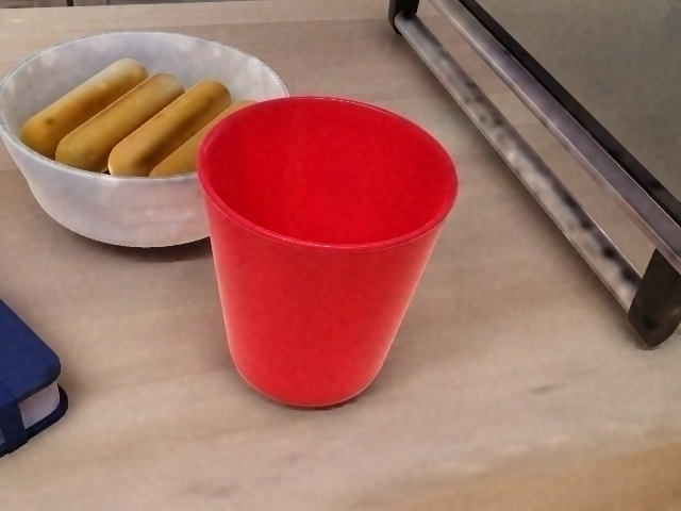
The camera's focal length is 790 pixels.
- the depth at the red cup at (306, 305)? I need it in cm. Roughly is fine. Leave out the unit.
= 22
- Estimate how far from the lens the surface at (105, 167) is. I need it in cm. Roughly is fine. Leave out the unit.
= 30
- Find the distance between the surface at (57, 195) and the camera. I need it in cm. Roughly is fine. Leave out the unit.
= 28
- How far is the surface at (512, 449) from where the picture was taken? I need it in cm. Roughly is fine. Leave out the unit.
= 26
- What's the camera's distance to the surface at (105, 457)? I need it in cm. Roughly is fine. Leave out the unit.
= 24
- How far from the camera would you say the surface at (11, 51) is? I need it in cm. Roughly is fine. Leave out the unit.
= 42
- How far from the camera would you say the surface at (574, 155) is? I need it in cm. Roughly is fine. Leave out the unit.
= 32
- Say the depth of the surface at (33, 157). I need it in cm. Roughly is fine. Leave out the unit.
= 27
